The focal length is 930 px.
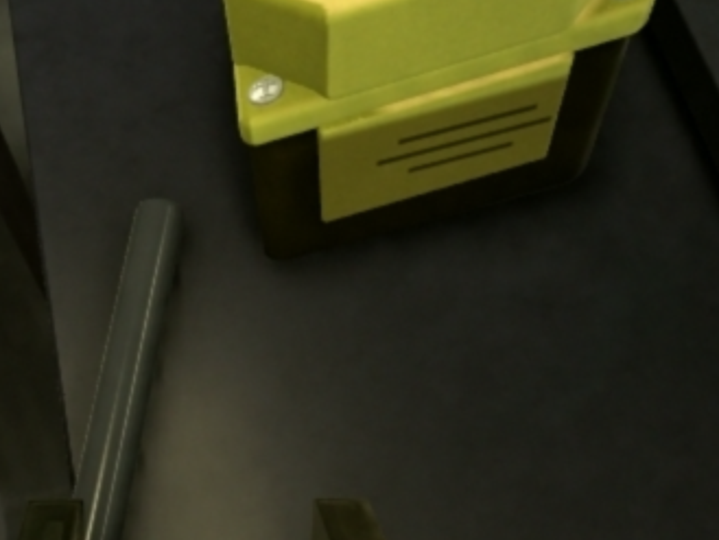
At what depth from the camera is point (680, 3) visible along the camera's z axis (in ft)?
0.750

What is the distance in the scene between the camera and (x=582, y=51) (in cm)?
18.8

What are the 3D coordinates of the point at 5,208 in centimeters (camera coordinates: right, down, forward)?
(-32.4, -5.7, 81.6)

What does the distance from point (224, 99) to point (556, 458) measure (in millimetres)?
112

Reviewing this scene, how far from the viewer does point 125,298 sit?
193mm

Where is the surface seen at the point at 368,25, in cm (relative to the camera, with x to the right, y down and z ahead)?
(0.1, -4.1, 15.8)

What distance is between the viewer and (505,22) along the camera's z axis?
0.560 ft

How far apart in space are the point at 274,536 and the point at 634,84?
138 millimetres

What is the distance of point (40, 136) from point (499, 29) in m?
0.113

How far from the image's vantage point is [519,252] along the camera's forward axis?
8.63 inches

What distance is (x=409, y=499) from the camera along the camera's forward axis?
193 mm

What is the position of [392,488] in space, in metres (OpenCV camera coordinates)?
(0.006, 0.044, 0.194)

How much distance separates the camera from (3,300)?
1.061 meters

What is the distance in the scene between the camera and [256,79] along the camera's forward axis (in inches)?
6.66

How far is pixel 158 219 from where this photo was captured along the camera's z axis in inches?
7.92
